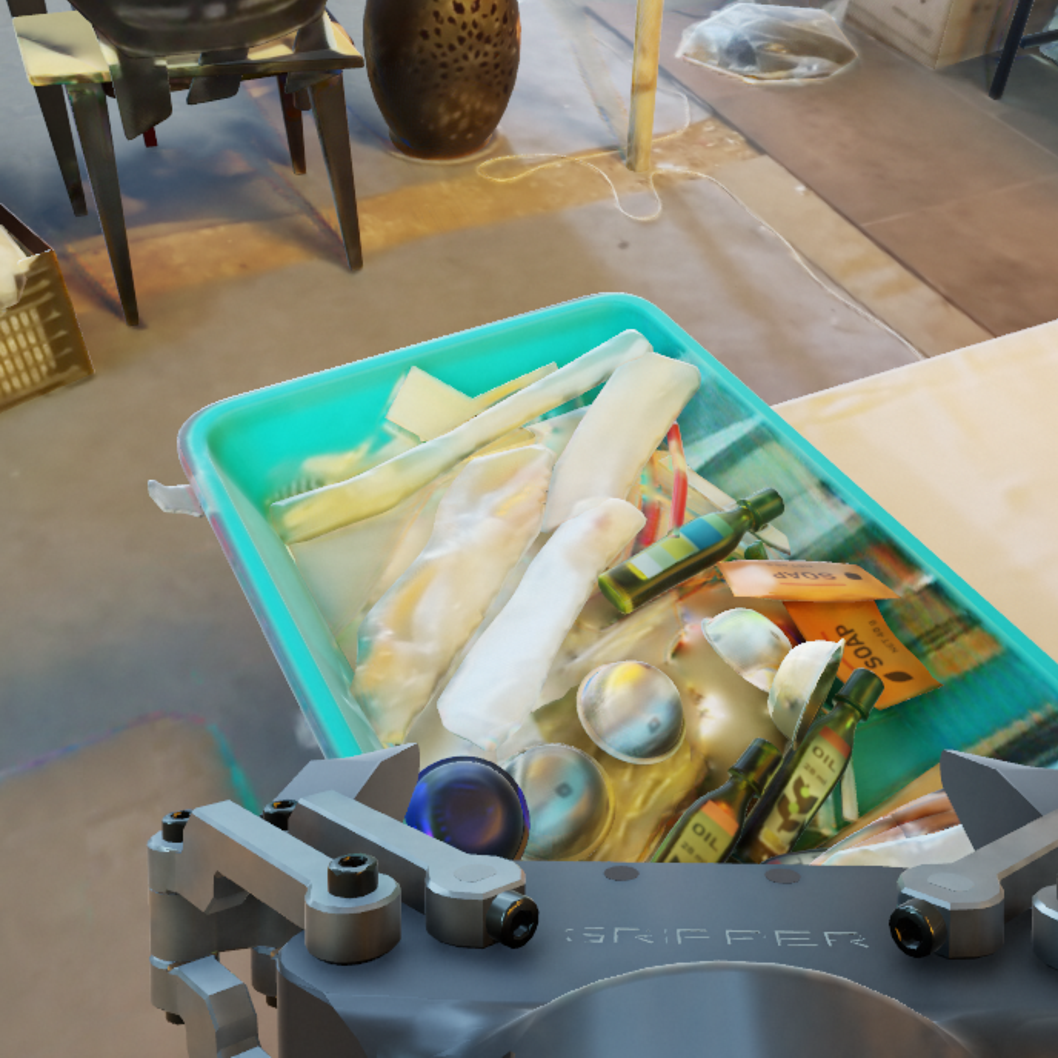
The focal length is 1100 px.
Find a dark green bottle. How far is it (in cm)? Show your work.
Pixel: (720, 532)
Opposite edges: (681, 527), (705, 570)
Size in pixels = sqrt((705 - 681)**2 + (570 - 527)**2) = 49 px
Real size ~ 2.7 cm
Distance = focal length * real size / size in pixels = 1100 * 2.7 / 49 = 60.6 cm
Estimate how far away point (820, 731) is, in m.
0.53
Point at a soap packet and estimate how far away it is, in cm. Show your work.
Pixel: (777, 583)
Opposite edges: (725, 580), (879, 580)
Size in pixels = 879 - 725 = 154 px
Real size ~ 8.6 cm
Distance = focal length * real size / size in pixels = 1100 * 8.6 / 154 = 61.4 cm
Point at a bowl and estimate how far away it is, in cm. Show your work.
Pixel: (649, 718)
Opposite edges: (578, 713), (684, 713)
Size in pixels = 684 - 578 = 106 px
Real size ~ 5.2 cm
Distance = focal length * real size / size in pixels = 1100 * 5.2 / 106 = 54.0 cm
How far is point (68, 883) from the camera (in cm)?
122.9
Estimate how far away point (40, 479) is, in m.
1.70
